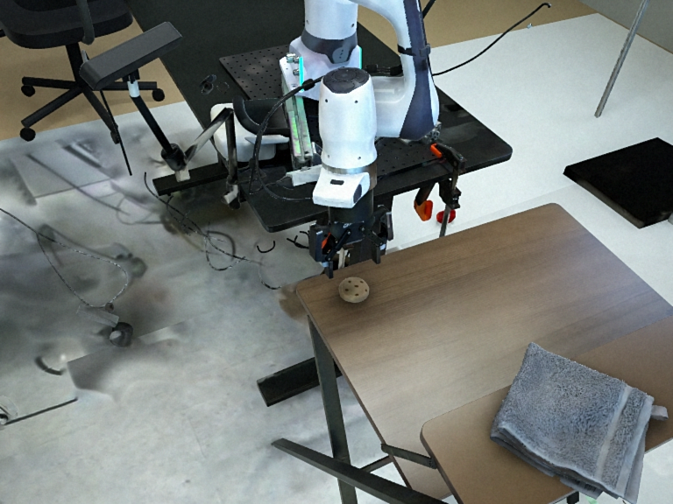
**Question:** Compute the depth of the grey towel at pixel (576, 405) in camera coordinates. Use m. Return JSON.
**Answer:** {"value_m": 0.77}

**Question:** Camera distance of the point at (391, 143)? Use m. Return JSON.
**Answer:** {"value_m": 1.30}

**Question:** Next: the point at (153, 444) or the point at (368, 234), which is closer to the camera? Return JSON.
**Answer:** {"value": "point at (368, 234)"}

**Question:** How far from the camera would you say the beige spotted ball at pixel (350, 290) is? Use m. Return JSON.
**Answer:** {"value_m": 1.05}

